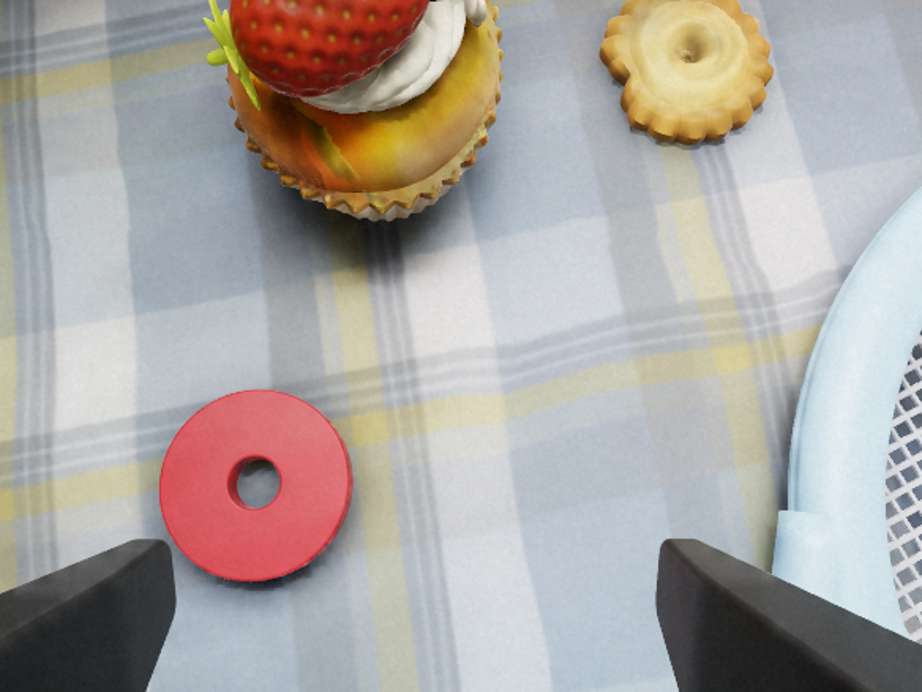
Q: How far sideways must you move the gripper to be aligned with the strawberry cupcake in m? Answer in JSON. Positive means right.
A: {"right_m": -0.007}
Q: What translation, sideways and vertical only, points the jaws at the small tan cookie in m? Answer in JSON. Use signs: + is right and up.
A: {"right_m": 0.067, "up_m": 0.074}
Q: Move the end effector until it points at the spot at (401, 373) — how far in each direction, sideways and vertical in m? Answer in JSON. Positive means right and up.
A: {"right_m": -0.008, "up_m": 0.004}
Q: how should the end effector move to reach the spot at (622, 650), relative to itself
(Unit: m) Answer in JSON. Positive means right and up and forward.
A: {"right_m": 0.044, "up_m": -0.055, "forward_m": 0.062}
